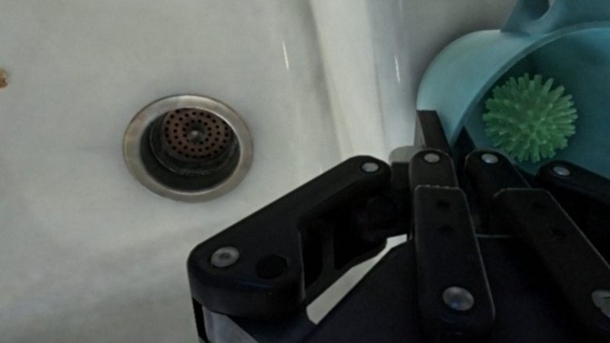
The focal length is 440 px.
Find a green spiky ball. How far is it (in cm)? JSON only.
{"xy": [544, 115], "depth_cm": 18.9}
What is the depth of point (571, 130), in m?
0.194
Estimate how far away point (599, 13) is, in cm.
13.9
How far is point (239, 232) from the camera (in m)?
0.094
